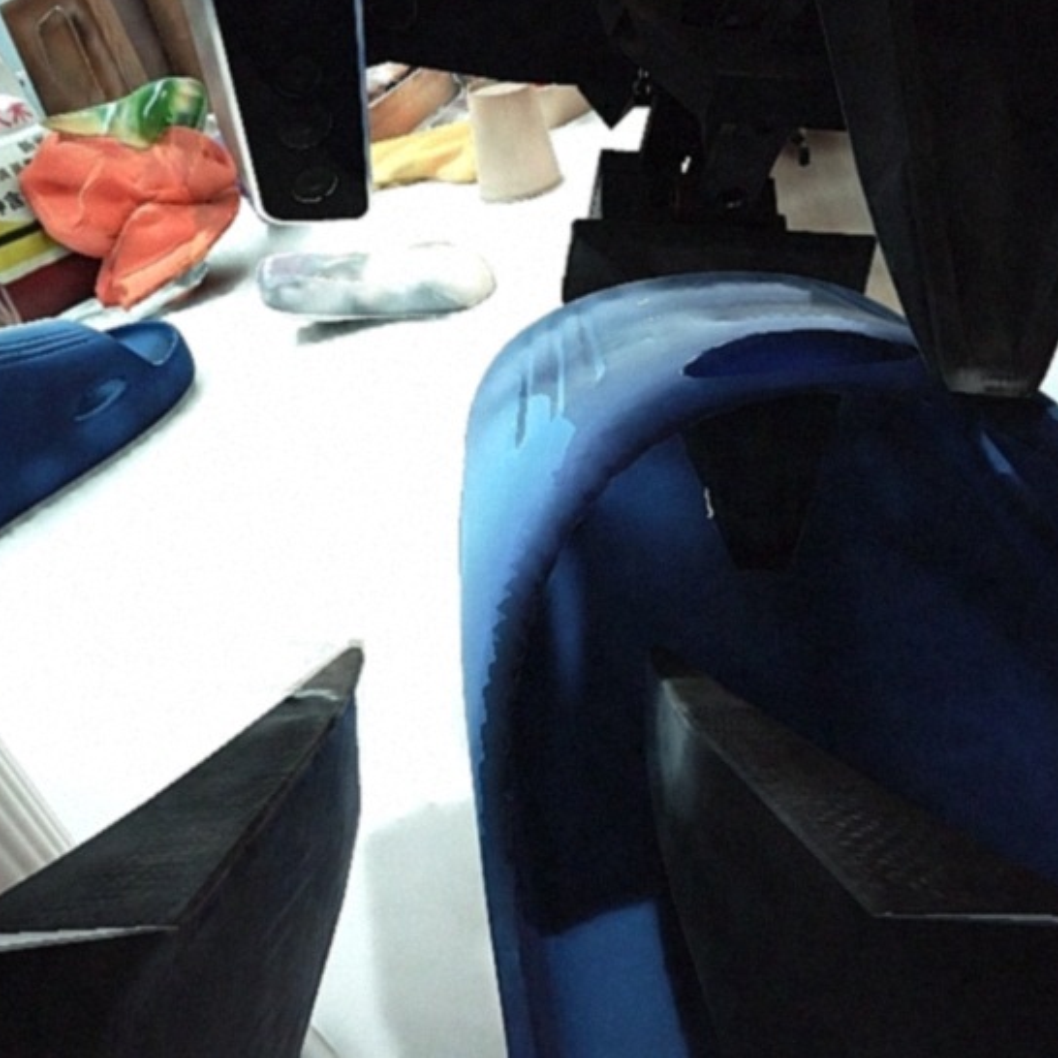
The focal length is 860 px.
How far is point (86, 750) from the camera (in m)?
0.313
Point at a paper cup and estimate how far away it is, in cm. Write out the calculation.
Pixel: (504, 146)
Edge pixels: (473, 143), (550, 135)
Apparent size = sqrt((550 - 473)^2 + (143 - 135)^2) = 77 px
True size: about 6.3 cm
Depth = focal length * true size / apparent size = 860 * 6.3 / 77 = 70.4 cm
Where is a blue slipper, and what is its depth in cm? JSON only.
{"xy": [62, 392], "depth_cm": 47.9}
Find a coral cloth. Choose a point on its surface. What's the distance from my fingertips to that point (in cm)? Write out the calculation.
Where the fingertips would meet: pixel (503, 672), depth: about 11.4 cm
Coral cloth: pixel (186, 194), depth: about 69.9 cm
Forward = object depth - fingertip depth = 69.9 - 11.4 = 58.5 cm
Right of the fingertips: about -23.2 cm
Down from the fingertips: about -27.1 cm
Total distance = sqrt(forward^2 + right^2 + down^2) = sqrt(58.5^2 + (-23.2)^2 + (-27.1)^2) = 68.5 cm
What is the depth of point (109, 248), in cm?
73.3
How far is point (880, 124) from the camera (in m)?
0.086
